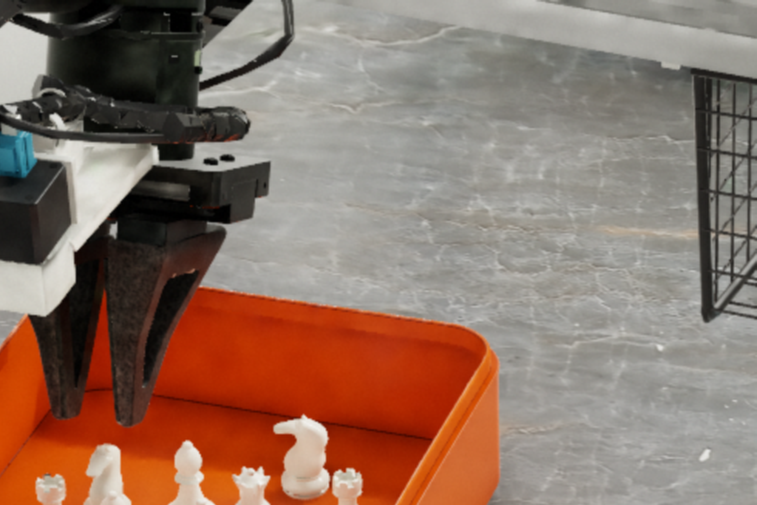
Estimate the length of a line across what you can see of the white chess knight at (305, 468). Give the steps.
True size ≈ 3.2 cm
Endpoints: (298, 418), (310, 498)
Size in the image = √((310 − 298)² + (498 − 418)²) = 81 px
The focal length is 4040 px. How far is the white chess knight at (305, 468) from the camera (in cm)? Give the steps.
Distance from the camera = focal length × true size / size in the image = 4040 × 3.2 / 81 = 159.6 cm
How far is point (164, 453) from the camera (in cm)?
156.8
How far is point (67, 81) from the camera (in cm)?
147.0
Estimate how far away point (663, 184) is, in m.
1.744
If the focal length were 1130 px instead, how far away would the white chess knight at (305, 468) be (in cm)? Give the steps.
Distance from the camera = focal length × true size / size in the image = 1130 × 3.2 / 81 = 44.6 cm
